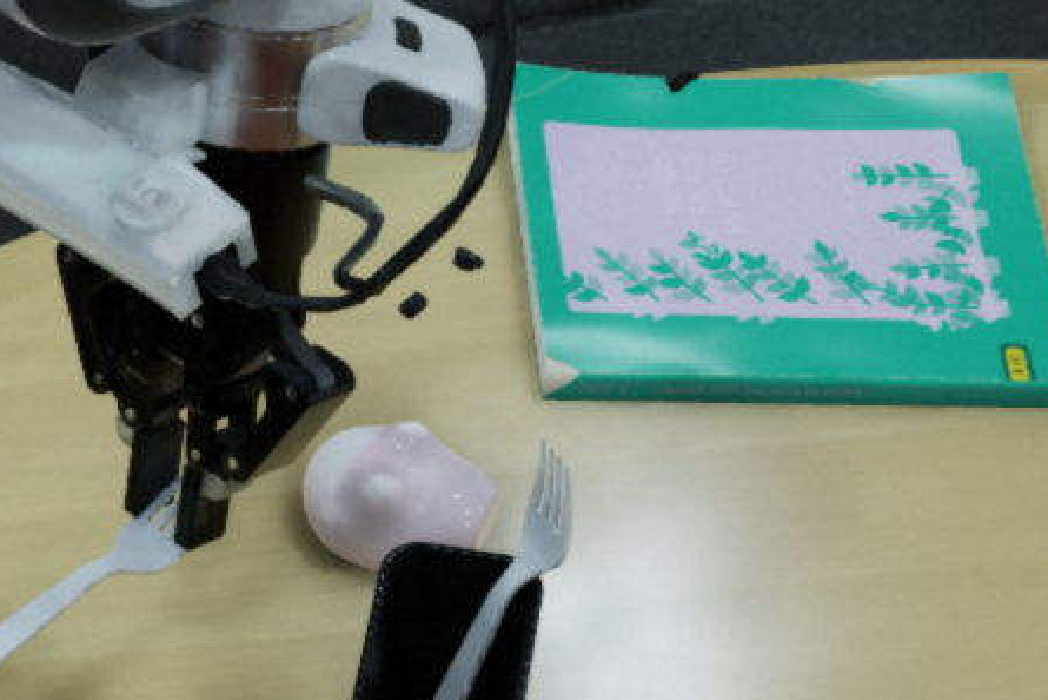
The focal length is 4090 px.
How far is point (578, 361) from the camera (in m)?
1.732
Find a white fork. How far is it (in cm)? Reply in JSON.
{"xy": [142, 547], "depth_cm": 154.8}
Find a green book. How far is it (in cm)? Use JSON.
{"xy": [686, 225], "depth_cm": 179.1}
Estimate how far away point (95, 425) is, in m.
1.710
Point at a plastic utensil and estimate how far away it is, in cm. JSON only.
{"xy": [535, 538], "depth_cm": 151.4}
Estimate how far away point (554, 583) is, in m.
1.668
